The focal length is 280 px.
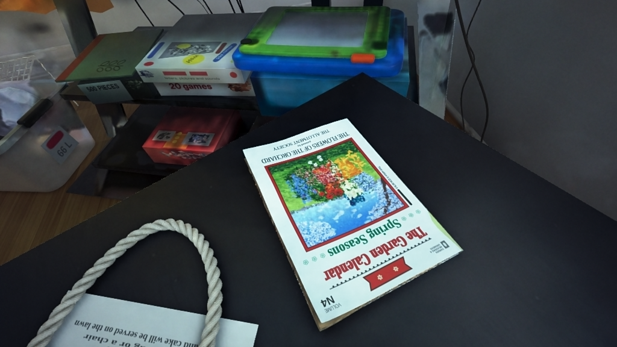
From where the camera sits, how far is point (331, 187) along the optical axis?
0.285 m

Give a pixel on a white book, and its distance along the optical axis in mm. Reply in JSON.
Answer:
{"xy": [304, 178], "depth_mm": 290}

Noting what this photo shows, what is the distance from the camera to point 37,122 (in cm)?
85.1

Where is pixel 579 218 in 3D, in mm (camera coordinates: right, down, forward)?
(244, 41, 255)

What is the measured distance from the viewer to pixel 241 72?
0.609m

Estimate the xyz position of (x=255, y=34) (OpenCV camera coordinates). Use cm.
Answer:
(-11.1, -29.1, 59.4)

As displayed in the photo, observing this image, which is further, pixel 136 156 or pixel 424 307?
pixel 136 156

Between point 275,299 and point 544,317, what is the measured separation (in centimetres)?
20.5

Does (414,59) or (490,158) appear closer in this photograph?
(490,158)

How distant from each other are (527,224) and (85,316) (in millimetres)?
393

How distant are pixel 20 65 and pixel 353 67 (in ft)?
4.389

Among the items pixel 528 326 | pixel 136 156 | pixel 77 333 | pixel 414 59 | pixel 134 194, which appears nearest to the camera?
pixel 528 326

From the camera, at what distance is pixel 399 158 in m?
0.317

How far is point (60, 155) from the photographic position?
0.911 meters

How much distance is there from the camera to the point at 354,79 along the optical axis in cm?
41.6

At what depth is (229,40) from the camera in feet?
2.232

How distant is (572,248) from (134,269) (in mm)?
387

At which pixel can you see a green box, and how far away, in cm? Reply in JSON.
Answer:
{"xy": [129, 48], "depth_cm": 75.7}

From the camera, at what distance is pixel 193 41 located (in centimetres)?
69.5

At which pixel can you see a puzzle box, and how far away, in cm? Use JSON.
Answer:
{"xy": [125, 84], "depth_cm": 68.3}
